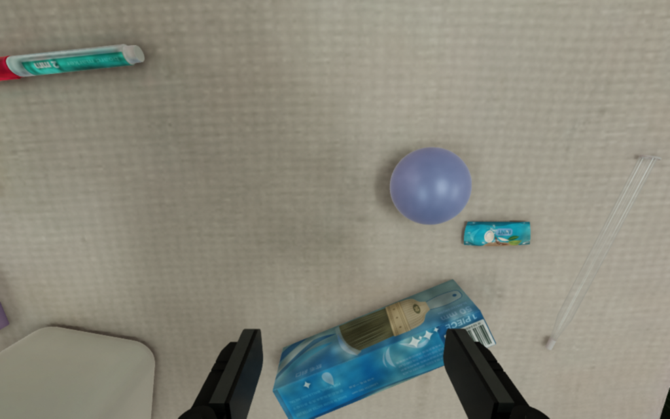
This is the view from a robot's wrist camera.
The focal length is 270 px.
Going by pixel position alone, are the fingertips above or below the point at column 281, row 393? above
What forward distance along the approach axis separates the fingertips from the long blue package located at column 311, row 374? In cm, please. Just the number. 8.6
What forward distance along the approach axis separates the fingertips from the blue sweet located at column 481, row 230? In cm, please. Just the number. 13.5
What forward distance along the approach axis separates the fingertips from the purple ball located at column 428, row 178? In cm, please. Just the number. 8.5
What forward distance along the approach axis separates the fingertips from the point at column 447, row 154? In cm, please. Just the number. 9.7
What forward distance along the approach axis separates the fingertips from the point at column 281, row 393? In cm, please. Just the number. 8.4
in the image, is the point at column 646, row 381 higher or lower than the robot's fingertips lower
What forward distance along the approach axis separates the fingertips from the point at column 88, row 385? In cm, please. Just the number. 7.4
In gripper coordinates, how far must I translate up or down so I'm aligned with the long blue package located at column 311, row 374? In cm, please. down 11.7
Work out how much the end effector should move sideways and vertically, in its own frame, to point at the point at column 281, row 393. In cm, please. left 5.8; down 13.7
